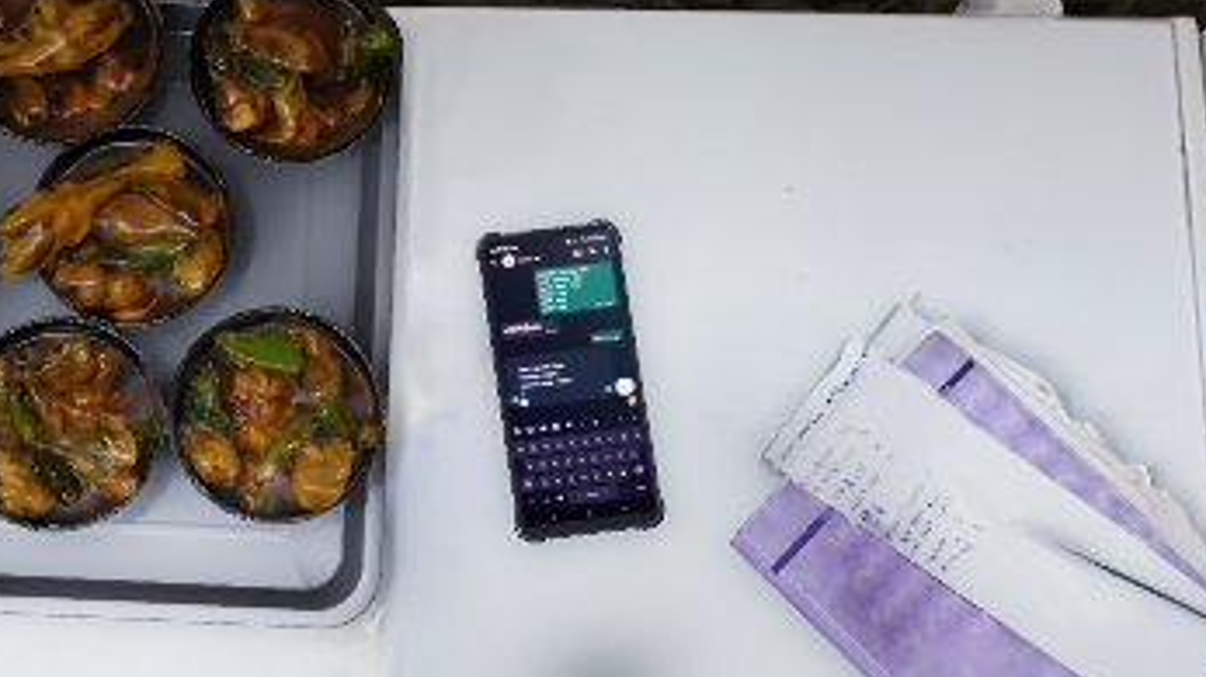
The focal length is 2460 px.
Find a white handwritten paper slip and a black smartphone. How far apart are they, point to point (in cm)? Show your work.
White handwritten paper slip: pixel (881, 456), depth ~ 125.5 cm
Black smartphone: pixel (550, 338), depth ~ 128.4 cm
Offset in the image plane ~ 17.6 cm
Depth offset = 128.4 - 125.5 = 2.9 cm
Total distance = sqrt(offset in the image plane**2 + depth offset**2) = sqrt(17.6**2 + 2.9**2) = 17.8 cm
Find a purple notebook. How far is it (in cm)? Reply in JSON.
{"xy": [919, 630], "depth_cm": 123.0}
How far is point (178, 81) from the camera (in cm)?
133.0
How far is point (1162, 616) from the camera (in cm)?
123.4
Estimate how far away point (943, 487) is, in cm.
125.1
